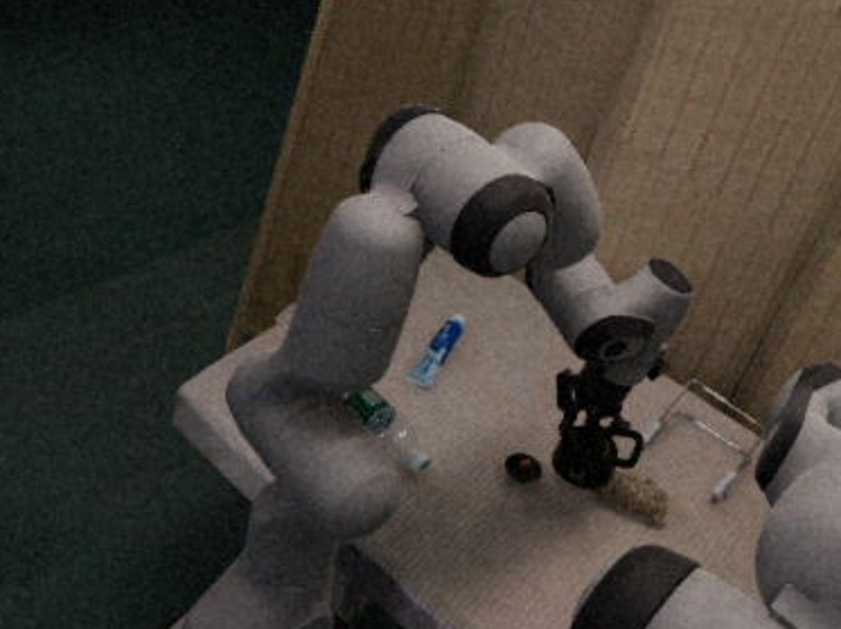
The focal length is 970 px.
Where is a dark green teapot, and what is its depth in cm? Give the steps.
Position in the image: (594, 463)
Edge pixels: (552, 456), (637, 460)
Apparent size = sqrt((637 - 552)**2 + (460 - 456)**2) = 85 px
Real size ~ 12.8 cm
Distance from the camera = focal length * real size / apparent size = 970 * 12.8 / 85 = 146.1 cm
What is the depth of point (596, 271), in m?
1.27
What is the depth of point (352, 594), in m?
2.13
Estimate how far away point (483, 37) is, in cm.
203.0
